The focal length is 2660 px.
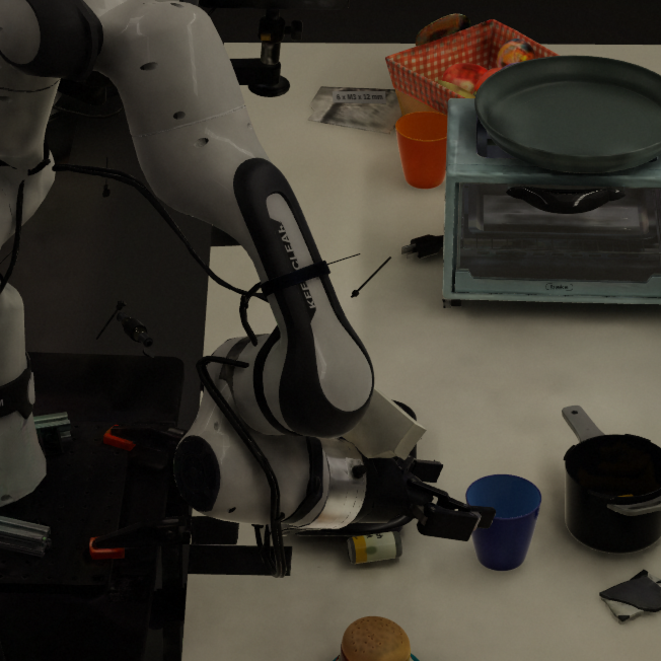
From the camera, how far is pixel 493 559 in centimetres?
275.0

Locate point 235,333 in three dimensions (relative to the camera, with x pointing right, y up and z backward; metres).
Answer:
(-0.112, -0.003, -3.148)

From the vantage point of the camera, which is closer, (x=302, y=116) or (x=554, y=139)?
(x=554, y=139)

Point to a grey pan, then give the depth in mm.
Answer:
(523, 100), 3195 mm

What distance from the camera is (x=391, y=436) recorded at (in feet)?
8.246

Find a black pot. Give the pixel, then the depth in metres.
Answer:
(626,522), 2.756 metres

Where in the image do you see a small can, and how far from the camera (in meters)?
(358, 553), 2.758 meters

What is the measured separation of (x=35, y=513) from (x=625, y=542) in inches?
25.17

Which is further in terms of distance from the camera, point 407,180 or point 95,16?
point 407,180

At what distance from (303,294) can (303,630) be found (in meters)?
0.431

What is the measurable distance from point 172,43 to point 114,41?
0.060 m

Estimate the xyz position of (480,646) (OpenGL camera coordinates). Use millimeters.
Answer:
(149, -316, -2663)

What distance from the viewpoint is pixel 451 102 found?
10.513ft

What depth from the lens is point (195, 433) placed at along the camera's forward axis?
2.461 meters

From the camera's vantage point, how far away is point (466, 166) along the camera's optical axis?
307.3 cm

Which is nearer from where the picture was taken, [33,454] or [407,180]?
[33,454]

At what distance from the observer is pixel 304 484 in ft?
8.178

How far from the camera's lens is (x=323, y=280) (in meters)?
2.431

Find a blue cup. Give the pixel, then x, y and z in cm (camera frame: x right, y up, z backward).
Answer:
[513, 546], at (18.8, -22.2, -273.7)

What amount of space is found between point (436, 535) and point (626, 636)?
24.5 centimetres

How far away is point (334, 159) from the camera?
137.93 inches
